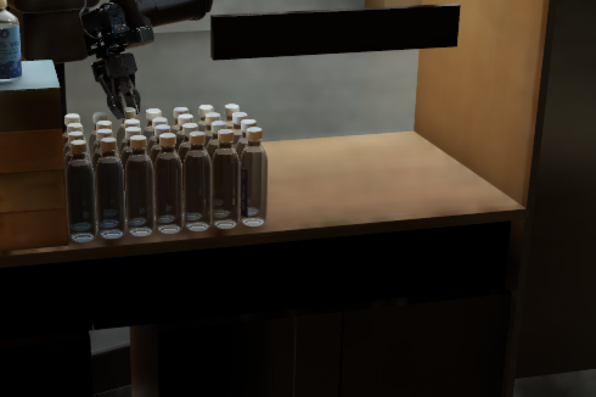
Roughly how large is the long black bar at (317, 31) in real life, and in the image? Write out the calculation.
Physical size: about 50.5 cm
Edges: (210, 37), (458, 24)
Size in the image = sqrt((458 - 210)^2 + (37 - 24)^2) = 248 px
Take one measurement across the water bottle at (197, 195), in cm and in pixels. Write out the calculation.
Physical size: about 20.6 cm
Edges: (197, 131), (197, 231)
Size in the image = 231 - 131 = 100 px
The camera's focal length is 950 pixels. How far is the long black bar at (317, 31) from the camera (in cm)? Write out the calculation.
Distance = focal length * physical size / size in the image = 950 * 50.5 / 248 = 193.4 cm
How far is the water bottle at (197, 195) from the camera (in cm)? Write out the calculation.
Distance = focal length * physical size / size in the image = 950 * 20.6 / 100 = 195.7 cm
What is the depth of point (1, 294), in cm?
193.5
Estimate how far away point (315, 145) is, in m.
2.487
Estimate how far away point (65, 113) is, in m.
2.711
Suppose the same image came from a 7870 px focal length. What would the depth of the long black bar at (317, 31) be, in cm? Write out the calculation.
Distance = focal length * physical size / size in the image = 7870 * 50.5 / 248 = 1602.6 cm
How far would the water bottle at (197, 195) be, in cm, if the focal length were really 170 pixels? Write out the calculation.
Distance = focal length * physical size / size in the image = 170 * 20.6 / 100 = 35.0 cm
